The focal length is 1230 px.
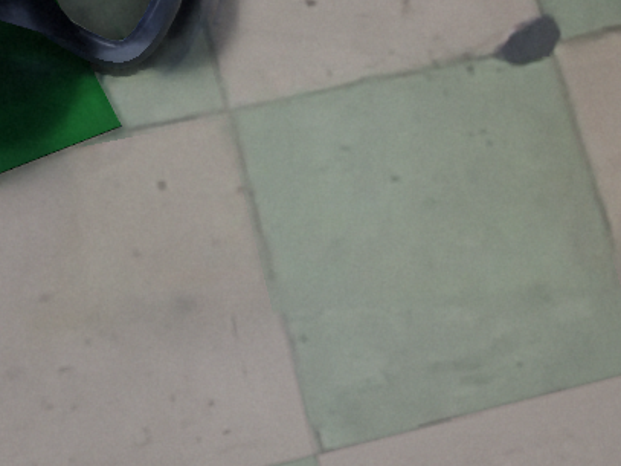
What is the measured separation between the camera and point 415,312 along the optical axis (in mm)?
1008

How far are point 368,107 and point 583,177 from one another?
7.69 inches

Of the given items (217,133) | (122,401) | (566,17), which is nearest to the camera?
(122,401)

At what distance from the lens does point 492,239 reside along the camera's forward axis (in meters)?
1.033

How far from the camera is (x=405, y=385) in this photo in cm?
99.3

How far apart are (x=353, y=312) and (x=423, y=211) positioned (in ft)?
0.347

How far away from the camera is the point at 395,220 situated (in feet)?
3.360

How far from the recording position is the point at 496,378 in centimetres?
100.6

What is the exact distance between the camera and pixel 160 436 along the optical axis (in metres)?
0.954

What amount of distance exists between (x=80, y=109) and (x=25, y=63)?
0.059 meters

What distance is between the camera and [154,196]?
998 millimetres

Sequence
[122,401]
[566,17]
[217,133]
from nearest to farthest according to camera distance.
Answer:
[122,401], [217,133], [566,17]

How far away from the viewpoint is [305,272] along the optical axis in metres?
1.002

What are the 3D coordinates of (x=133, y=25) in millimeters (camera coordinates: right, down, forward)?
(-149, -174, 1030)

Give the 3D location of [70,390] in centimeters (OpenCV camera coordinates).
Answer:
(-18.5, 12.2, 95.2)

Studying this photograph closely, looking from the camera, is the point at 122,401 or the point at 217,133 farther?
the point at 217,133

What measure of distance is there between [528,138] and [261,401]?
324mm

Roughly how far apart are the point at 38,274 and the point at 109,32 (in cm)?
21.2

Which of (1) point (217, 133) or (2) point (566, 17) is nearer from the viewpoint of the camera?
(1) point (217, 133)

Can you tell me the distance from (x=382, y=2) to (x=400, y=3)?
0.64 inches

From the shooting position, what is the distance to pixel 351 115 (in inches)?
40.96

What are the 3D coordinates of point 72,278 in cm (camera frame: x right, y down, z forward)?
(-18.8, 3.6, 97.3)

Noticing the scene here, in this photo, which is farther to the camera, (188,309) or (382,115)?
(382,115)
